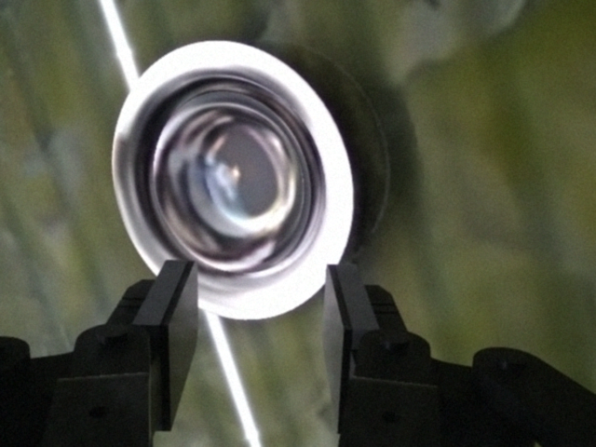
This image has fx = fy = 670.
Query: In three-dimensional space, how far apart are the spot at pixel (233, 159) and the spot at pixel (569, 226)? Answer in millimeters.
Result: Around 124 mm
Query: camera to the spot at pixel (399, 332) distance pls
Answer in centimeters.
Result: Around 11.5 cm
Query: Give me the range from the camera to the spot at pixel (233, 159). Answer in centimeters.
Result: Around 26.0 cm
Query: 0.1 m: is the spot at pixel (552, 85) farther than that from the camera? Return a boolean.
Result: True
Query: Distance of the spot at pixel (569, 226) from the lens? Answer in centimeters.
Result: Around 21.3 cm
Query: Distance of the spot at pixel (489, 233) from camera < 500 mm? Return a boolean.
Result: True
